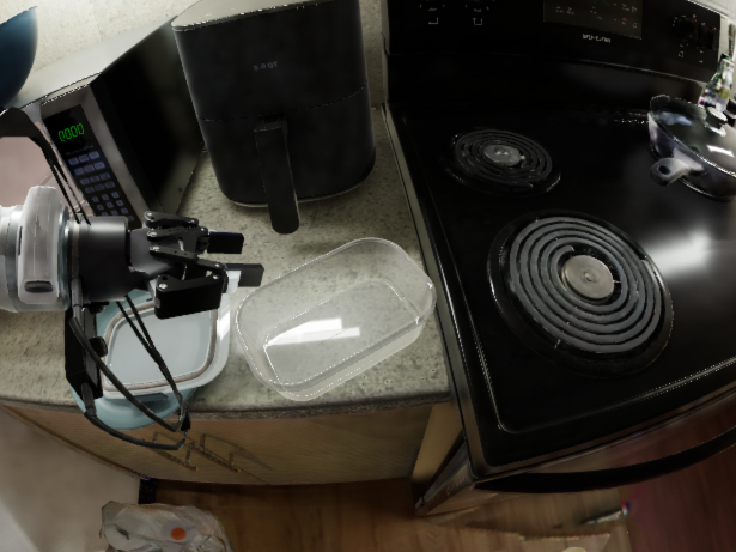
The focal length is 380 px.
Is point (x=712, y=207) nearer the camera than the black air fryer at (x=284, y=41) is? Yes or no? no
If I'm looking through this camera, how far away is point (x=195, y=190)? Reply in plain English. Point (x=195, y=190) has a depth from the camera of 62.1 centimetres.
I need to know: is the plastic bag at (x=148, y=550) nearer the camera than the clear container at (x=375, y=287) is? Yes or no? no
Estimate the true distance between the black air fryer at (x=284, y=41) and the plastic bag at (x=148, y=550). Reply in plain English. The Euclidean distance from the black air fryer at (x=284, y=41) to the plastic bag at (x=148, y=550) measures 107.0 centimetres.
